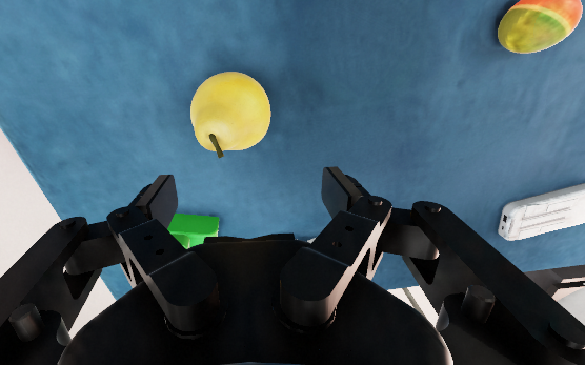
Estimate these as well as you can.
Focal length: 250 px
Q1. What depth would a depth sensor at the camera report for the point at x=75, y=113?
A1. roughly 21.8 centimeters

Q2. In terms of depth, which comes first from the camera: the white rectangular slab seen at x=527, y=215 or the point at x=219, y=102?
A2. the point at x=219, y=102

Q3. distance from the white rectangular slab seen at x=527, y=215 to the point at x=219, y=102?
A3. roughly 44.0 centimeters

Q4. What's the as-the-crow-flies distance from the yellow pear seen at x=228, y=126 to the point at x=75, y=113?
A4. roughly 18.6 centimeters

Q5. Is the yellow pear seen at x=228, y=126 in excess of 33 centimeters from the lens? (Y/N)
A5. N

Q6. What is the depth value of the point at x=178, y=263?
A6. roughly 5.9 centimeters

